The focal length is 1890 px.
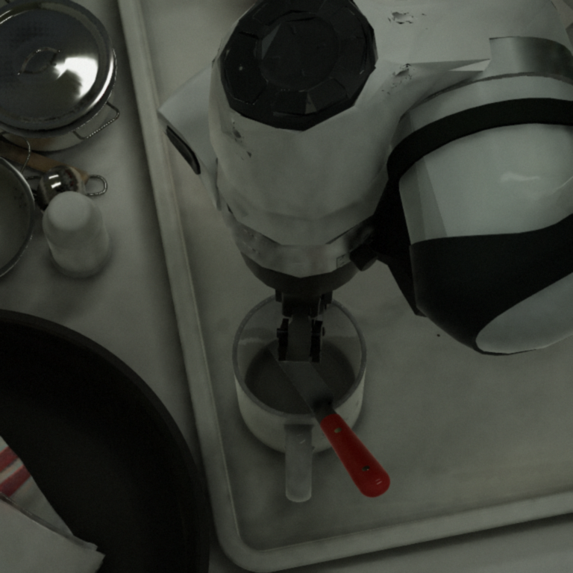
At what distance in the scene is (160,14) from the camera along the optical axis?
4.323 ft

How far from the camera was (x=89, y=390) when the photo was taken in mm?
1216

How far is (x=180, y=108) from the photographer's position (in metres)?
0.999

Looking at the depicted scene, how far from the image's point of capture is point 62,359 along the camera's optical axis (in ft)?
3.971

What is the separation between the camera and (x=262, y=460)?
1213 mm

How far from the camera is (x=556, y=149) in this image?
86.1cm

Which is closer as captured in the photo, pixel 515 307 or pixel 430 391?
pixel 515 307

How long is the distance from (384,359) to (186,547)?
181 millimetres

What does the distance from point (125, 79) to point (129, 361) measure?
0.670 feet

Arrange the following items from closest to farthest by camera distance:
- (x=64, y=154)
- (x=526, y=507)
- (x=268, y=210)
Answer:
(x=268, y=210)
(x=526, y=507)
(x=64, y=154)

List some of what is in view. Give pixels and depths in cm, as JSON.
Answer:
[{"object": "red handled utensil", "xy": [356, 462], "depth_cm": 105.0}, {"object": "small bottle", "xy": [70, 261], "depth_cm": 123.6}]

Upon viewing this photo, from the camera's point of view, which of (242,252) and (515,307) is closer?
(515,307)

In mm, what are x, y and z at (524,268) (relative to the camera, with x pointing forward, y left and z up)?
(834, -105, 8)

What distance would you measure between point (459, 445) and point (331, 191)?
1.209 feet

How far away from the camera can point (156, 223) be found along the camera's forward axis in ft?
4.176

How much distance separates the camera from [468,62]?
864mm

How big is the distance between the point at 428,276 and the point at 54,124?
45.8 centimetres

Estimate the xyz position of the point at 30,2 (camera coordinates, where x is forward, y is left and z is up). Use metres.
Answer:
(1.285, 0.174, 0.193)
